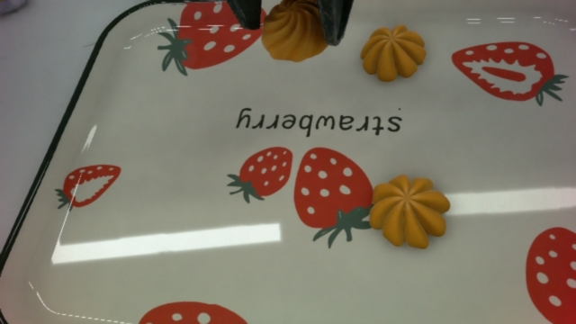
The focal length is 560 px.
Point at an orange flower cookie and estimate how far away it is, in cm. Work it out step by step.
Position in the image: (409, 200)
Edge pixels: (374, 206), (444, 217)
Apparent size = sqrt((444 - 374)^2 + (217 - 206)^2) = 71 px
Actual size ≈ 3.8 cm
Distance = focal length * actual size / apparent size = 560 * 3.8 / 71 = 30.0 cm
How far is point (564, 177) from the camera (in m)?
0.307
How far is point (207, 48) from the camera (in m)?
0.419
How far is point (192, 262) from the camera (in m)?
0.330
